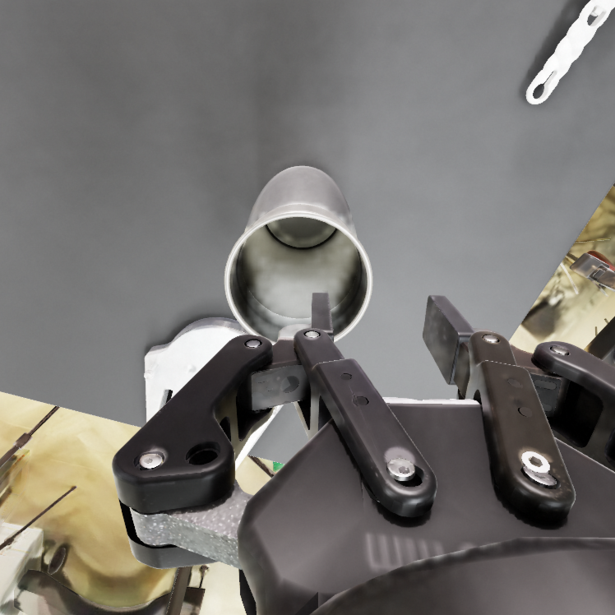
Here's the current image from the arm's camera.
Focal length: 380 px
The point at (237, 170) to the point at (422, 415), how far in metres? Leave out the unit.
0.370
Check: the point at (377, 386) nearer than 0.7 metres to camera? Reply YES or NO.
YES
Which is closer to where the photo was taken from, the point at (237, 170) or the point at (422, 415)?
point at (422, 415)
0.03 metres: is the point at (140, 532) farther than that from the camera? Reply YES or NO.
YES
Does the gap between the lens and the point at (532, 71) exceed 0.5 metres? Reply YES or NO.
NO
